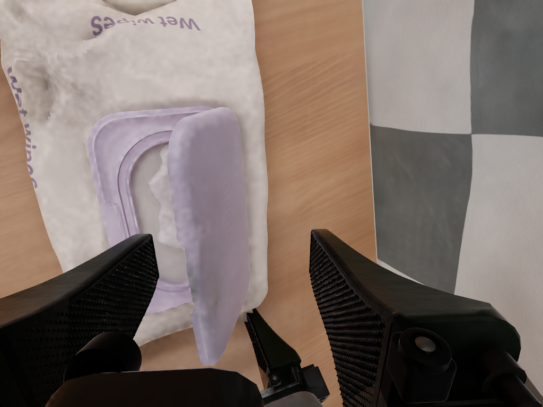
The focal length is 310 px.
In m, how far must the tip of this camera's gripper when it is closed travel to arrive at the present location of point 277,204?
0.14

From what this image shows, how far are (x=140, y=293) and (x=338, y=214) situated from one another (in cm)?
22.2

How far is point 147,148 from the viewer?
14.1cm

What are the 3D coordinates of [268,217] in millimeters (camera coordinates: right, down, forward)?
(-3, 12, 266)

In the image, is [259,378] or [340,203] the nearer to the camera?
[340,203]

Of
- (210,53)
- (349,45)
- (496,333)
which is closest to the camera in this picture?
(496,333)

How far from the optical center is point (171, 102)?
0.466 ft

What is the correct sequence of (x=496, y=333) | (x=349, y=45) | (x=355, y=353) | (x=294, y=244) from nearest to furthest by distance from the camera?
(x=496, y=333), (x=355, y=353), (x=349, y=45), (x=294, y=244)

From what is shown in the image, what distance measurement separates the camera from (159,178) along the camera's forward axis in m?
0.15

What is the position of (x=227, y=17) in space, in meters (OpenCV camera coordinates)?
(-0.022, -0.092, 0.152)

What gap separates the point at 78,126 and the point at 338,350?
0.13m

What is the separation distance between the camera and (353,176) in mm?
290

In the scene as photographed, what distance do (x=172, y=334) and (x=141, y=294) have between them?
0.601 ft

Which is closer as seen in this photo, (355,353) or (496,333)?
(496,333)

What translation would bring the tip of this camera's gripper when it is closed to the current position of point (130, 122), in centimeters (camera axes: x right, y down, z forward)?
(-4.7, -5.5, 1.2)

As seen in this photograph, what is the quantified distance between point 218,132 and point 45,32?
0.248 feet

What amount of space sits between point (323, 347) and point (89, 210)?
30.9cm

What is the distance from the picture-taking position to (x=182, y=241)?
0.10m

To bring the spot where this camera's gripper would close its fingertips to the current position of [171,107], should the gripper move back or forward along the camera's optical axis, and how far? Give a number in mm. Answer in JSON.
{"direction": "forward", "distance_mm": 21}

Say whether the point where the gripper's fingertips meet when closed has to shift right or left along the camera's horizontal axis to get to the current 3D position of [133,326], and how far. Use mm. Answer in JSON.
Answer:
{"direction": "left", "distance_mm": 31}

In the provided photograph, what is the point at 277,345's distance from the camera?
21.5 cm

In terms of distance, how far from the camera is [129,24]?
0.14 m

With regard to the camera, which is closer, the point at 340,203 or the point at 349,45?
the point at 349,45

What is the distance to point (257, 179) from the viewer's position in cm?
17.6

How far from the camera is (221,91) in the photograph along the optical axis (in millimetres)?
151

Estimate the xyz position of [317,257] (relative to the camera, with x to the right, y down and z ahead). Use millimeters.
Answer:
(17, 19, 110)
